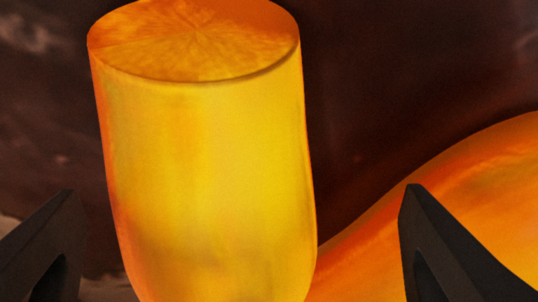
1. Figure out the distance from the fingertips to pixel 390,79.
~2.3 in
2. Should the end effector go left or right so it's aligned with pixel 296,79?
right
3. What side-to-side motion aligns the claw with pixel 37,82?
left by 2.4 in
4. If the gripper moves 2.7 in in the direction it points, is it still short of pixel 37,82, or not?
no
5. Would pixel 296,79 remain out ahead of the end effector after it moves 0.89 in forward?
no
